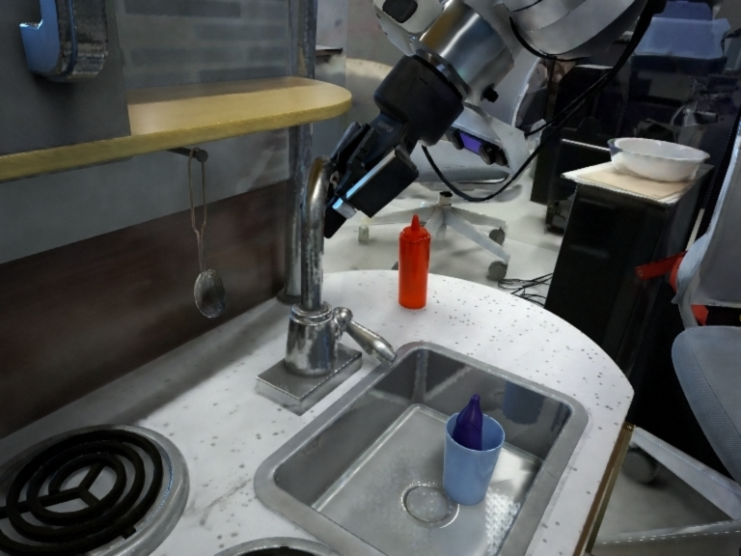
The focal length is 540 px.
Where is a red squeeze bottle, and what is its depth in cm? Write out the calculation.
Location: (419, 246)
Edges: (413, 309), (414, 215)
Apparent size = sqrt((414 - 413)^2 + (309 - 215)^2) = 94 px
Real size: about 11.0 cm
Distance from the camera = focal length * real size / apparent size = 540 * 11.0 / 94 = 63.2 cm
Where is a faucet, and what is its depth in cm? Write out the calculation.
Location: (312, 238)
Edges: (303, 308), (327, 155)
Apparent size = sqrt((327 - 303)^2 + (308 - 155)^2) = 155 px
Real size: about 12.8 cm
Distance from the camera = focal length * real size / apparent size = 540 * 12.8 / 155 = 44.6 cm
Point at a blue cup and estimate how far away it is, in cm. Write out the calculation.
Location: (470, 477)
Edges: (443, 457), (496, 461)
Apparent size = sqrt((496 - 443)^2 + (461 - 457)^2) = 53 px
Real size: about 4.3 cm
Distance from the camera = focal length * real size / apparent size = 540 * 4.3 / 53 = 43.8 cm
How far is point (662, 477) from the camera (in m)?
1.18
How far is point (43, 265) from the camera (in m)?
0.40
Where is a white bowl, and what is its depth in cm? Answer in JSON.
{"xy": [649, 153], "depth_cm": 134.2}
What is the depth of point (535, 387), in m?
0.50
